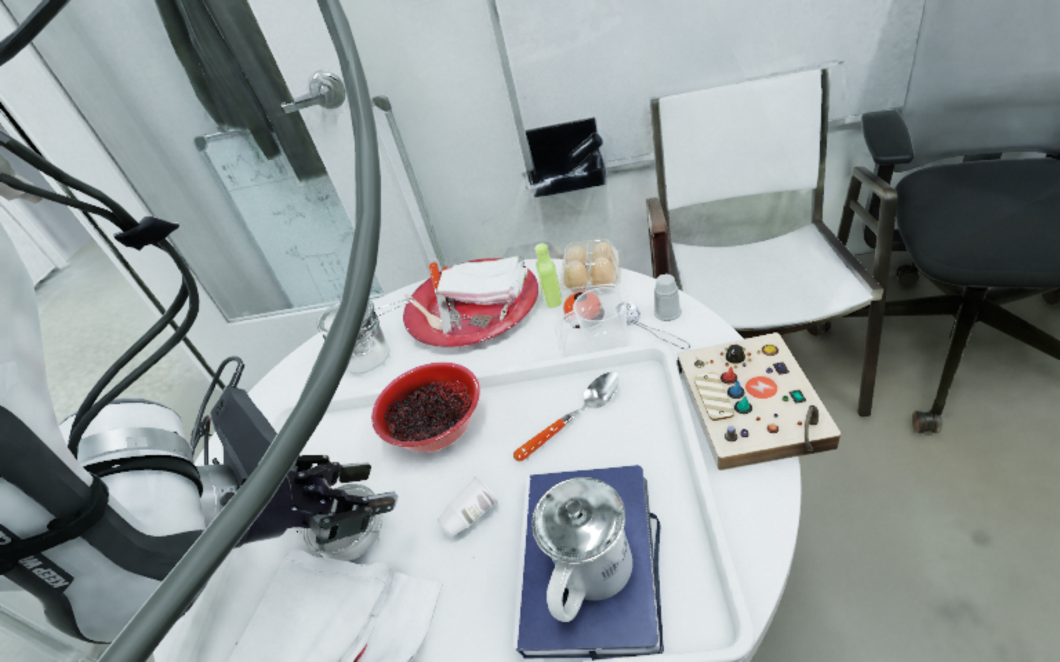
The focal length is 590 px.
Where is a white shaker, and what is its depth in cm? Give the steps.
Pixel: (481, 502)
Opposite edges: (444, 530), (488, 486)
Size in the image = √((488 − 444)² + (530 − 486)²) = 62 px
Physical size ≈ 7.4 cm
Distance from the camera = focal length × physical size ÷ size in the image = 590 × 7.4 ÷ 62 = 70.4 cm
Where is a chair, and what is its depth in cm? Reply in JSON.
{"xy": [690, 145], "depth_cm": 162.1}
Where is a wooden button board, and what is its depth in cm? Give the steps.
Pixel: (765, 404)
Opposite edges: (695, 413), (814, 389)
Size in the image = √((814 − 695)² + (413 − 389)²) = 121 px
Physical size ≈ 15.4 cm
Distance from the camera = focal length × physical size ÷ size in the image = 590 × 15.4 ÷ 121 = 75.1 cm
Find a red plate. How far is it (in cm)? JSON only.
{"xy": [428, 334], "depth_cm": 104.3}
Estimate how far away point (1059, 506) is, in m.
1.32
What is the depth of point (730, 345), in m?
0.83
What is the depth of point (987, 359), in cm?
166.1
